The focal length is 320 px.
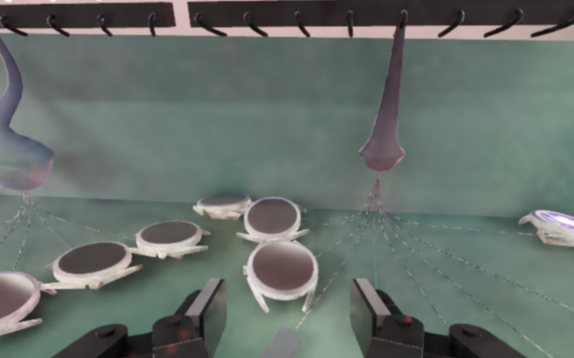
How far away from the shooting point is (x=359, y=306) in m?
0.13

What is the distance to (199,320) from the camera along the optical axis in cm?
11.0

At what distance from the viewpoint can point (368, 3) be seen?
20.7 centimetres

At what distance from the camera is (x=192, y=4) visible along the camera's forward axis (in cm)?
21.9

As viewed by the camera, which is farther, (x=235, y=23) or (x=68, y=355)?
(x=235, y=23)

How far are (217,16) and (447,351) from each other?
8.85 inches

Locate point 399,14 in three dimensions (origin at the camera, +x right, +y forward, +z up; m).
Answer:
(0.072, 0.208, 0.105)

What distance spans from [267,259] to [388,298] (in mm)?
98

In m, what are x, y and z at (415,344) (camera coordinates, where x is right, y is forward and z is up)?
(0.036, 0.091, -0.046)

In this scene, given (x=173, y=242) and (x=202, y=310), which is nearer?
(x=202, y=310)

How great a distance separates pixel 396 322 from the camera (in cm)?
10.2

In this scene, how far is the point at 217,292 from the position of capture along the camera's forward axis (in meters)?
0.13

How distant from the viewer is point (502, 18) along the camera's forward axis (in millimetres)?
202

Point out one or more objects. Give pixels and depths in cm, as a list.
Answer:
- watch [269, 259]: 21.3 cm

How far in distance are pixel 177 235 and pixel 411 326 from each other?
0.18 m

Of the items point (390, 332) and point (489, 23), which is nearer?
point (390, 332)

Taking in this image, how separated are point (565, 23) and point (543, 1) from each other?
0.02 m

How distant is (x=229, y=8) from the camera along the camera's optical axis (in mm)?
217
